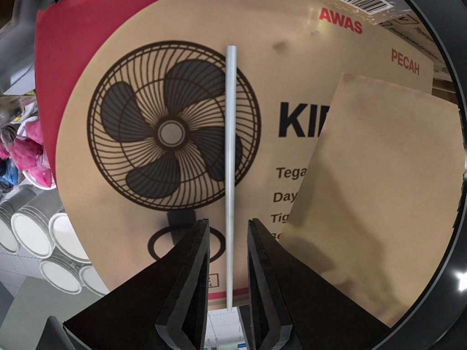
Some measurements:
Up or down from the gripper's aim in the wrist cam: how far to the light grey rod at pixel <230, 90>? Offset is 0.057 metres up.
What distance along the pointing axis separates the jaws from the light grey rod? Around 0.063 metres to go.
Does the robot need to move its hand up or down, as its camera sees things, to point at the spot at pixel <69, 21>? Should be up.
Across and up/down, how far is the spot at pixel <90, 173> from where the TCP is pointing? Roughly 0.108 metres left and 0.007 metres up.
How far would the fingers have to move in a straight line to touch the spot at pixel <60, 178>? The gap is 0.145 metres.
Where's the spot at pixel <69, 21> relative to the claw, left or right? Left for the spot at pixel <69, 21>.
what depth is the spot at pixel <69, 21> at Maybe 0.081 metres.
